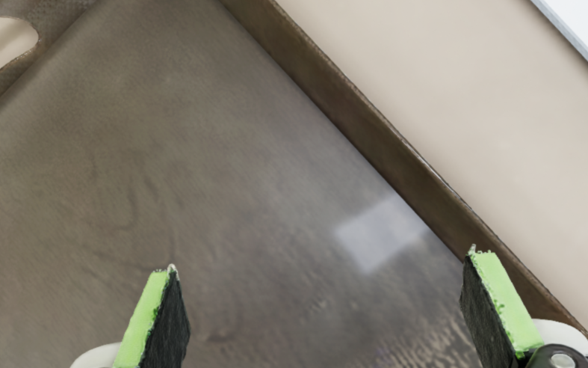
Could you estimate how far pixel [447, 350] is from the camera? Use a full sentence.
Seen from the camera, pixel [447, 350] lies at a depth of 9.6 inches.

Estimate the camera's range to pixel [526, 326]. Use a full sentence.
From the lens, pixel [526, 326] is about 4.6 inches away.

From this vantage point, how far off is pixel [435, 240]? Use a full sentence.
The z-distance from the camera to pixel [435, 240] is 9.7 inches.

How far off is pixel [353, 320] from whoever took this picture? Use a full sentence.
The distance from the camera to pixel [353, 320] is 10.0 inches.

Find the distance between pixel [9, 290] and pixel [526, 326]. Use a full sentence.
As the crow flies, pixel [9, 290] to pixel [526, 326] is 10.8 inches.

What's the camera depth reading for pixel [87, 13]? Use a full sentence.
In camera coordinates, pixel [87, 13] has a depth of 11.1 inches.

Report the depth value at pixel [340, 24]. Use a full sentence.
The z-distance from the camera to pixel [340, 24] is 10.3 inches.

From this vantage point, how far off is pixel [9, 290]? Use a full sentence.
The distance from the camera to pixel [9, 290] is 11.3 inches.

